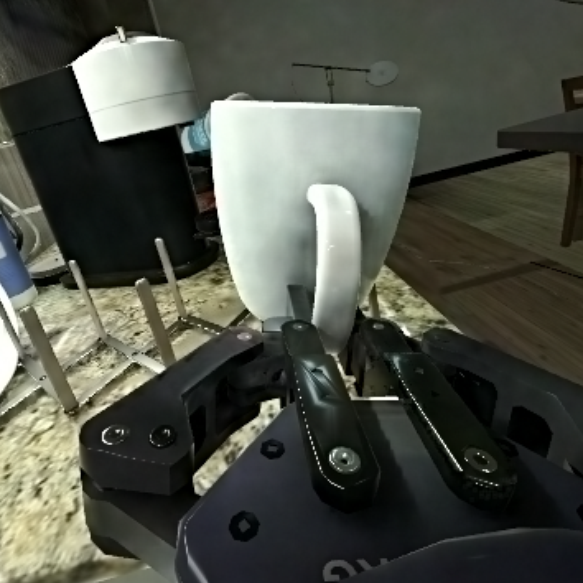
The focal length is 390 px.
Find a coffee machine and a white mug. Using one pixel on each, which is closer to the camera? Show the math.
Coffee machine: at (61, 129), depth ≈ 50.1 cm
White mug: at (346, 162), depth ≈ 14.4 cm
Comparison: 14.4 < 50.1
Closer to the camera: white mug
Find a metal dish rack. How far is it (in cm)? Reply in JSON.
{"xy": [63, 396], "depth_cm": 30.3}
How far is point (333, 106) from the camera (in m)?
0.137
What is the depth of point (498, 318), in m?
1.670
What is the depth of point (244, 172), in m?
0.155
